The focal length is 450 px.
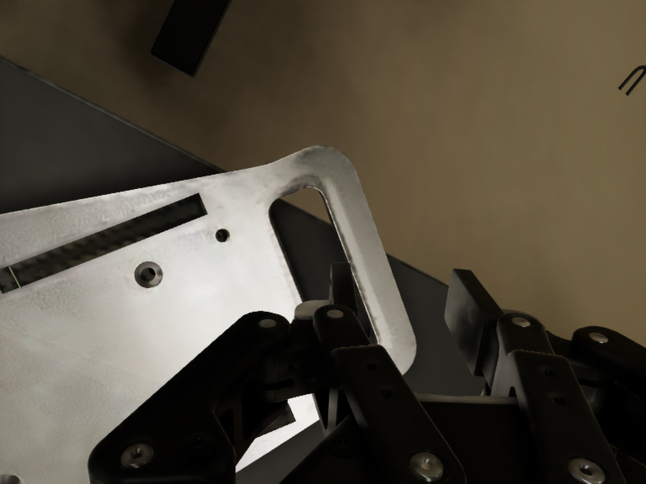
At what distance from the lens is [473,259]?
0.996 meters

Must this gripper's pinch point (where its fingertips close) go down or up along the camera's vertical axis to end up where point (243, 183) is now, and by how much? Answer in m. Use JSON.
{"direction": "up", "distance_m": 0.044}

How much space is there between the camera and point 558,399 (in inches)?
3.55

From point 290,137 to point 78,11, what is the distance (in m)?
0.445

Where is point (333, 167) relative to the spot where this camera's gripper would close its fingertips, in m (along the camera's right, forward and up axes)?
(-0.023, 0.040, 0.052)

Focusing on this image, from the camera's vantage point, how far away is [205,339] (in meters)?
0.216

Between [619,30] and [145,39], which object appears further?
[619,30]

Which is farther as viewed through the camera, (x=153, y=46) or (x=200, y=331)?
(x=153, y=46)

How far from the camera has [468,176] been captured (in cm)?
96.7

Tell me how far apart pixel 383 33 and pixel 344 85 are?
0.419 feet

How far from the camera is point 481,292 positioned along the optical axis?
0.484ft

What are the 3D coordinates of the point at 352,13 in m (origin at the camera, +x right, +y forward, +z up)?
(0.059, 0.890, 0.448)

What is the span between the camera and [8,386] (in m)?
0.208

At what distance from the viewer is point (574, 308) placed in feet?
3.425

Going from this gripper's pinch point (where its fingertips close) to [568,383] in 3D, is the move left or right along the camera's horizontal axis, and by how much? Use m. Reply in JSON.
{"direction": "right", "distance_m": 0.023}

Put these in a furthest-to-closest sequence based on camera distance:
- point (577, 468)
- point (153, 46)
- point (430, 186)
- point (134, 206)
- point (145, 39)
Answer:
point (430, 186), point (145, 39), point (153, 46), point (134, 206), point (577, 468)

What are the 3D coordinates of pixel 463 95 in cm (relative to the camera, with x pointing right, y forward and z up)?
(29.2, 94.0, 30.4)

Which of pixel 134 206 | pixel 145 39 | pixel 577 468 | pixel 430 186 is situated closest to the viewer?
pixel 577 468

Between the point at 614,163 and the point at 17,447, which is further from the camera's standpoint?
the point at 614,163

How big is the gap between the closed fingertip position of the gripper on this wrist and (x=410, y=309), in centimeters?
8.0

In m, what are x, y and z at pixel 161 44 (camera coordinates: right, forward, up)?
(-0.277, 0.774, 0.337)

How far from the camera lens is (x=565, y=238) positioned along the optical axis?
101.5cm

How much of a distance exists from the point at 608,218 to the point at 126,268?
3.600 feet

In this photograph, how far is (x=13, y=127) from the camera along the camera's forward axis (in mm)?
210

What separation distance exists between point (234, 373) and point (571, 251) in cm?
109.0
